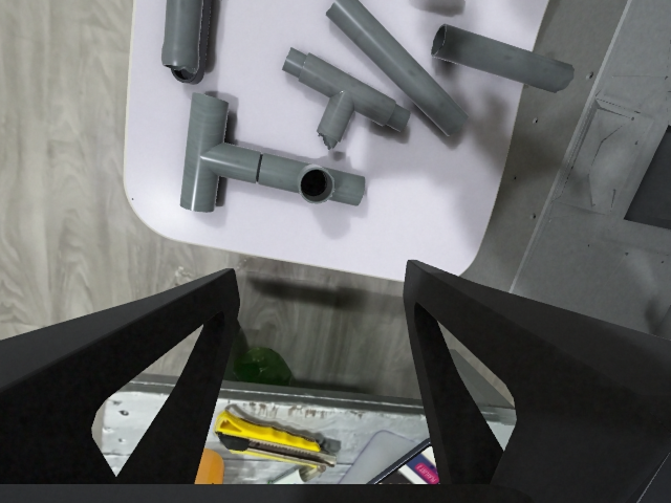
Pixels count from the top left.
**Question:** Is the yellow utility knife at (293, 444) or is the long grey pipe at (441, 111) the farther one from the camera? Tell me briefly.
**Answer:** Looks like the yellow utility knife.

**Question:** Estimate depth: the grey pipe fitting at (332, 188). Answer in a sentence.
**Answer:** Its depth is about 0.282 meters.

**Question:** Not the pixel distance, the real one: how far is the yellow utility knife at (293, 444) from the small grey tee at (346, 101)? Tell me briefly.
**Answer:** 0.376 meters

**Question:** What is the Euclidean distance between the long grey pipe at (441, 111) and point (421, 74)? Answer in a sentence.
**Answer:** It comes to 0.039 meters.

